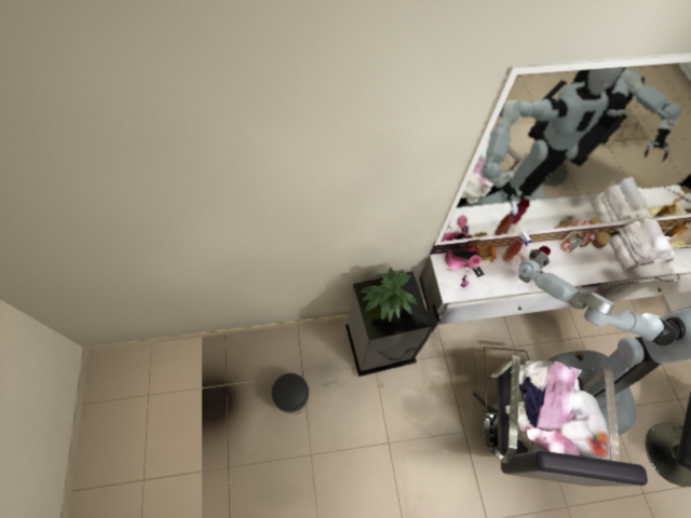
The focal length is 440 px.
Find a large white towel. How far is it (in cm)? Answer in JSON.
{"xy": [578, 430], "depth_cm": 231.8}
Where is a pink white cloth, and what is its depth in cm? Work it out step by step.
Pixel: (542, 439)
Opposite edges: (528, 436), (576, 445)
Size in pixels = √((576 - 528)² + (445 - 436)²) = 49 px
Physical size ≈ 24.9 cm
Distance from the camera = focal length × physical size / size in pixels = 440 × 24.9 / 49 = 223.6 cm
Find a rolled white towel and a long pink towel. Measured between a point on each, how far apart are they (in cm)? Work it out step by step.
Rolled white towel: at (654, 234), depth ≈ 240.0 cm
Long pink towel: at (556, 397), depth ≈ 238.2 cm
Offset in the image plane ≈ 104.1 cm
Depth offset = 240.0 - 238.2 = 1.8 cm
Distance = √(offset in the image plane² + depth offset²) = √(104.1² + 1.8²) = 104.1 cm
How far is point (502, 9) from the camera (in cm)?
123.2
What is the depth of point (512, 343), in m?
3.258
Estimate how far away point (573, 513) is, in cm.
275.8
